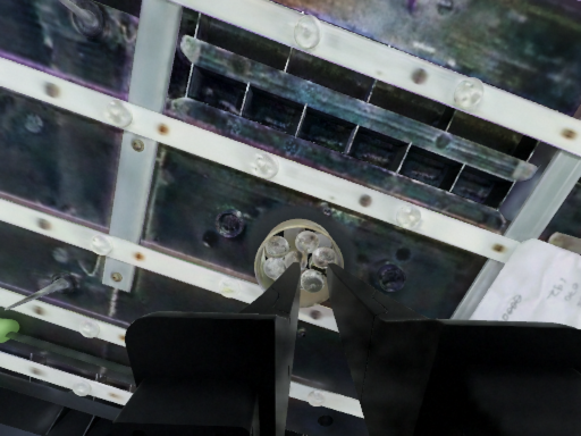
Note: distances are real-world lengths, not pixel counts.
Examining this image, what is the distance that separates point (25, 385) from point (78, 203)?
20.1 cm

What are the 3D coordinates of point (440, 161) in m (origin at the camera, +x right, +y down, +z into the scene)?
(0.104, -0.039, 0.132)

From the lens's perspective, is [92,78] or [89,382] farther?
[89,382]

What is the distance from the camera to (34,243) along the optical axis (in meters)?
0.145

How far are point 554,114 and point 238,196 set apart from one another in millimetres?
195

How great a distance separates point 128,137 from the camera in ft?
0.403

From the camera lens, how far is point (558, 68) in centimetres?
11.1

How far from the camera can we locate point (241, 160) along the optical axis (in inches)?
4.76

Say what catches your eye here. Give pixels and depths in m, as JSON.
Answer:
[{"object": "clear disc", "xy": [312, 283], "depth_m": 0.123}, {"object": "white strip", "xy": [77, 386], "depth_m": 0.163}, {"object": "green handled screwdriver", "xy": [5, 335], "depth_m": 0.153}]

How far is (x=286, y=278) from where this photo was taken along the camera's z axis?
0.082 m

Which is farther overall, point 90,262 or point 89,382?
point 89,382

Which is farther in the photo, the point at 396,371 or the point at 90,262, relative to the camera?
the point at 90,262

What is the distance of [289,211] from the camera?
0.437 ft

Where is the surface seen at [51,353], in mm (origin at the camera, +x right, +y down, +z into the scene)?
(-210, 119, 167)

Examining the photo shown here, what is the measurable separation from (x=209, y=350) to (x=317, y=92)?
135 mm

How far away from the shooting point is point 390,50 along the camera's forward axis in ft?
0.349

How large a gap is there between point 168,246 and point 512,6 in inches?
10.13

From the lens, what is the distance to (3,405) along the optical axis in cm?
18.4
